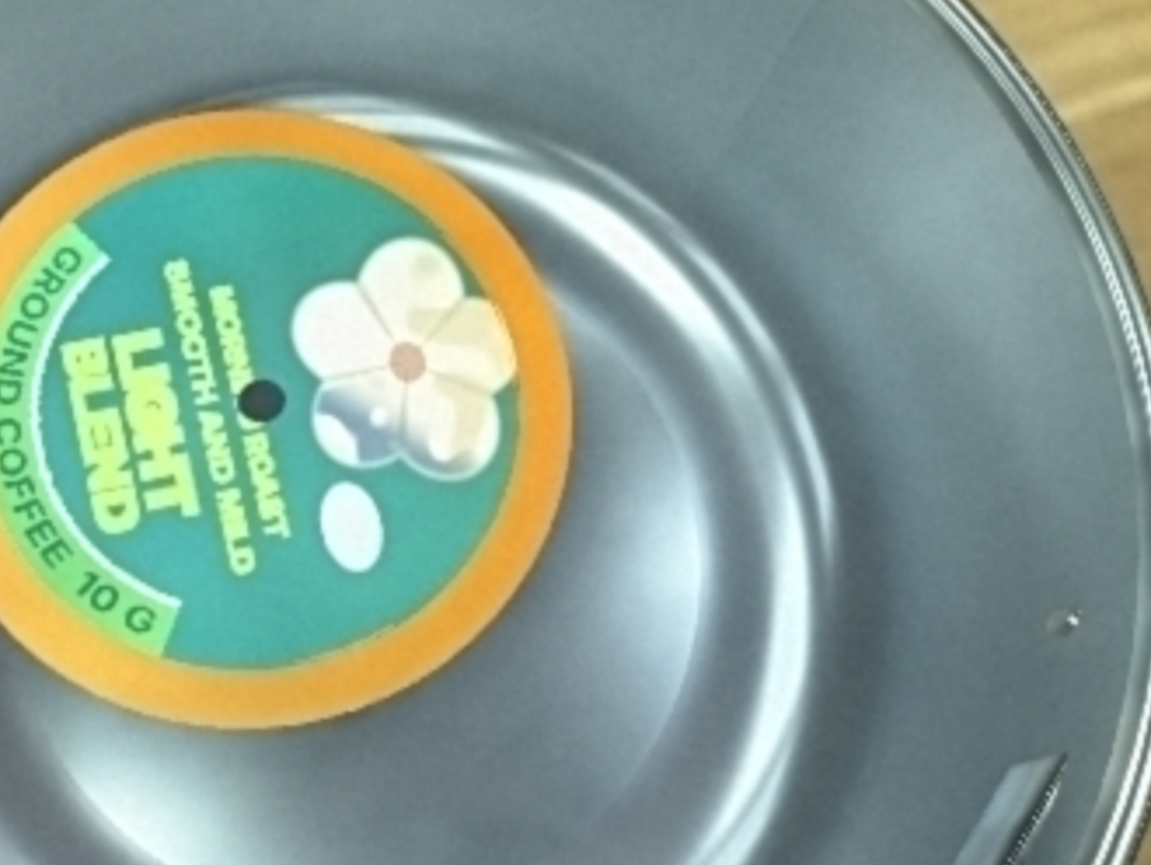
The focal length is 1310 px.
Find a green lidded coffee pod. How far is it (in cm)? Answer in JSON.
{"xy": [158, 329], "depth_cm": 10.5}
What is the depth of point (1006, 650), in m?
0.114
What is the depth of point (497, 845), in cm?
13.9
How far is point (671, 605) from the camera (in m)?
0.148
